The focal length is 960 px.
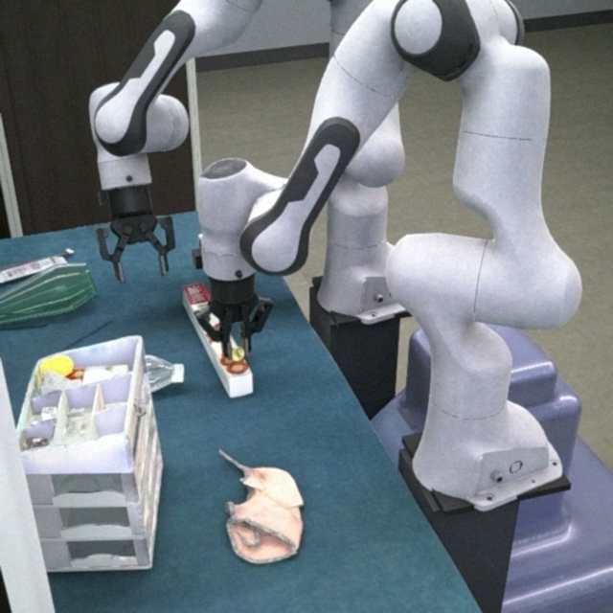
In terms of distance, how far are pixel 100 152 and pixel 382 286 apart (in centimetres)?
56.5

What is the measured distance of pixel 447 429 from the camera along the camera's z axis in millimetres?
1359

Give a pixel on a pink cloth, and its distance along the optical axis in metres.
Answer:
(260, 523), 1.330 metres

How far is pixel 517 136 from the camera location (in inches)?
46.09

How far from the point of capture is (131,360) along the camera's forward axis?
1.354 meters

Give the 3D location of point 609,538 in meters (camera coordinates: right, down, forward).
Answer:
(0.573, 0.439, 1.813)

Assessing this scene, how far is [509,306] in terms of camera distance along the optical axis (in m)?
1.221

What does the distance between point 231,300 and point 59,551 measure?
0.468 m

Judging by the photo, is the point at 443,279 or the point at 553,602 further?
the point at 553,602

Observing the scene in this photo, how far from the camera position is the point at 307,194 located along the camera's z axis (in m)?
1.330

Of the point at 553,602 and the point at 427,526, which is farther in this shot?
the point at 553,602

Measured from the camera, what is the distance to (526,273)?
1.204 meters

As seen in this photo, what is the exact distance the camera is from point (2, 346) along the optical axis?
1729 millimetres

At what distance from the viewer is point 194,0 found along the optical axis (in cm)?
149.9

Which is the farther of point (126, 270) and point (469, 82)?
point (126, 270)

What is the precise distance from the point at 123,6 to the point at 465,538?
5.148ft

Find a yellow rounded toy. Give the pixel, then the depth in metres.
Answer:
(67, 365), 1.315 metres

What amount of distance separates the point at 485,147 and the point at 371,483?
1.773 feet

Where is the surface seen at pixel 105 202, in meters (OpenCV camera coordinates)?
(-0.366, -0.190, 1.751)
